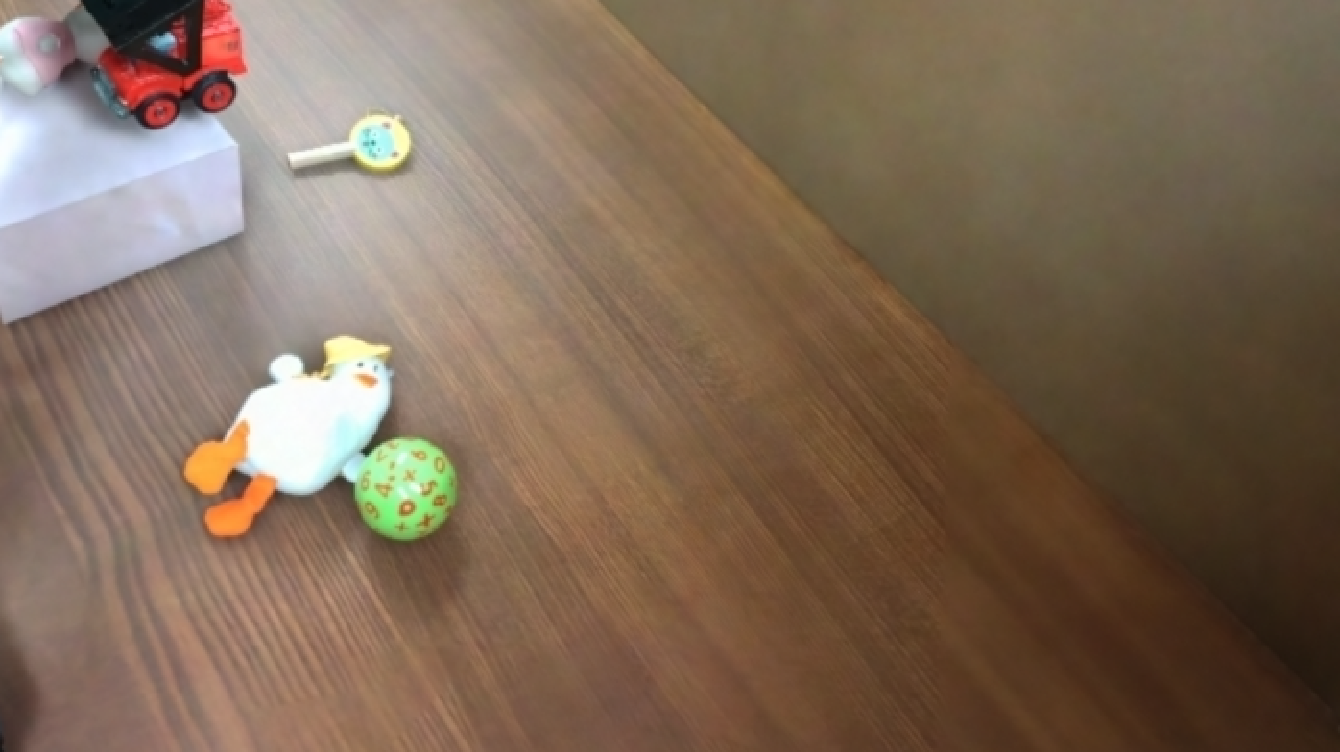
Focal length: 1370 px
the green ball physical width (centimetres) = 6.5
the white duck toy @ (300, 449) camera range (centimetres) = 88.4
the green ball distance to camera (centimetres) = 87.5
